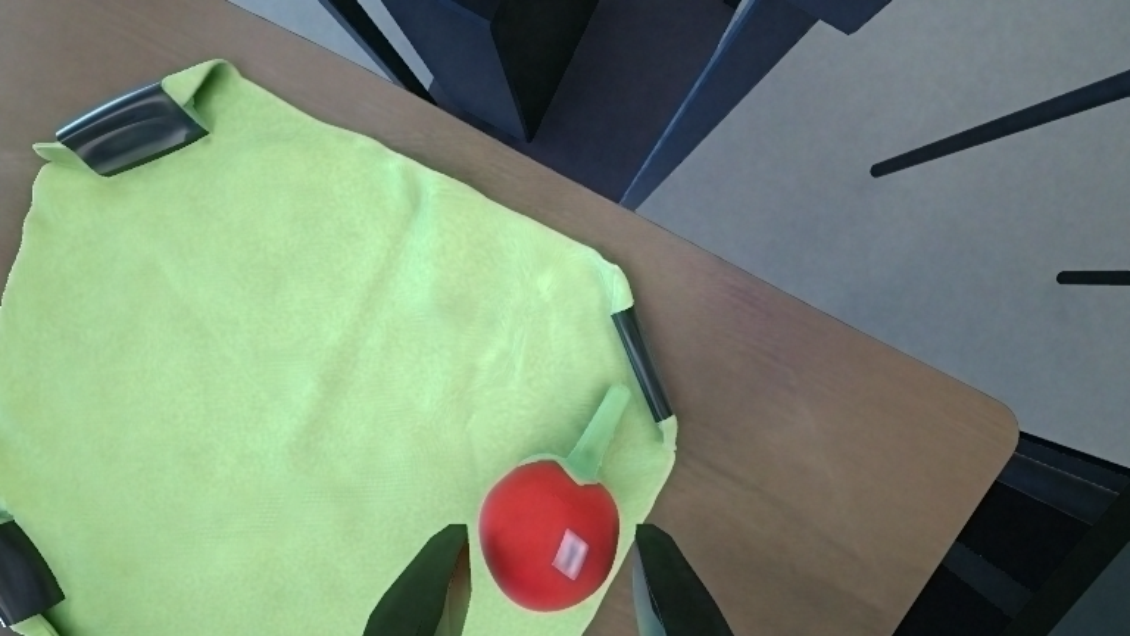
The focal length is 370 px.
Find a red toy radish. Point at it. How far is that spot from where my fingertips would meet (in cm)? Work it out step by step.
Where the fingertips would meet: pixel (552, 555), depth ≈ 12.6 cm
Red toy radish: pixel (528, 554), depth ≈ 11.5 cm
Forward = object depth - fingertip depth = 11.5 - 12.6 = -1.1 cm
Right of the fingertips ≈ -0.7 cm
Down from the fingertips ≈ -0.7 cm
Total distance = sqrt(forward^2 + right^2 + down^2) = sqrt((-1.1)^2 + (-0.7)^2 + (-0.7)^2) = 1.5 cm
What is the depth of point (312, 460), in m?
0.167
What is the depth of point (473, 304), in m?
0.158
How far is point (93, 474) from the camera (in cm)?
17.1
